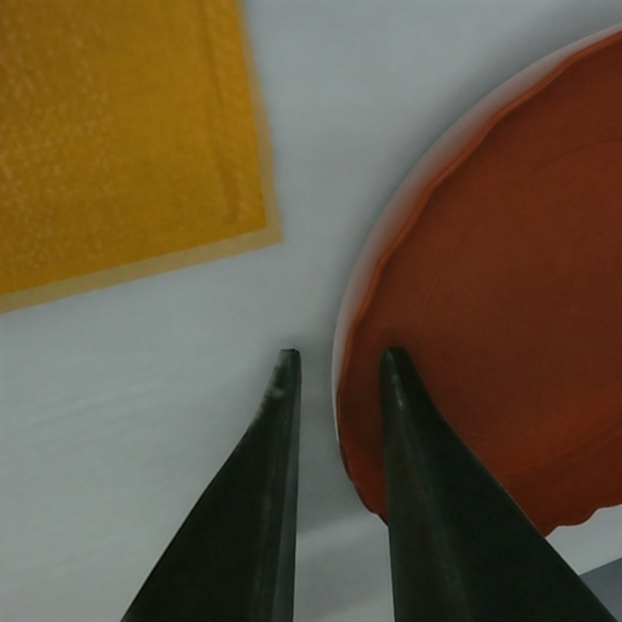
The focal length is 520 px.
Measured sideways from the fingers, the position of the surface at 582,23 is 2.2 inches right.
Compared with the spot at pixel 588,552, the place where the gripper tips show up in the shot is higher.
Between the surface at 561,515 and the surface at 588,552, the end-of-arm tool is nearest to the surface at 561,515.
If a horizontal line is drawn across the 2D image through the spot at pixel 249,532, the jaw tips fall above it.
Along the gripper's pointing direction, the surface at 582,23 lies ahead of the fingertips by 1.2 inches.
